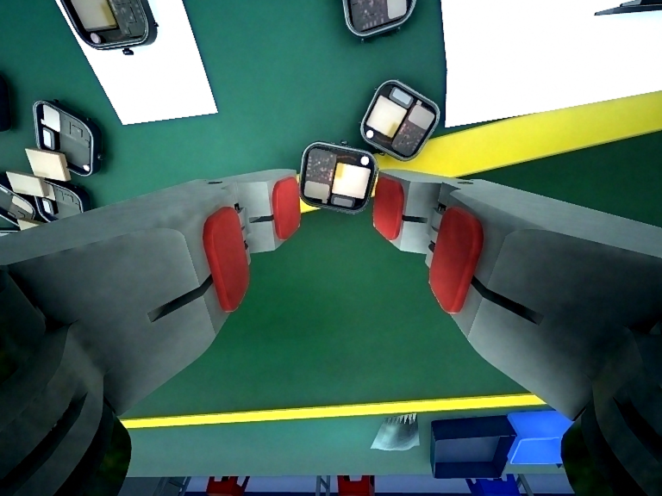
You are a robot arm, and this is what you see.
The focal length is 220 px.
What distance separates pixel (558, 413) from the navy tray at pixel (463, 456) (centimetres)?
That's roughly 22.6 cm.
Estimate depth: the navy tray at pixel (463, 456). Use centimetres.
46.0 cm.
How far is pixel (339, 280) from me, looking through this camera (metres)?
About 0.233 m from the camera.
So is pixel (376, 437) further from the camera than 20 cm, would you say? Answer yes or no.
yes
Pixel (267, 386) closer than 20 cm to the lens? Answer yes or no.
no
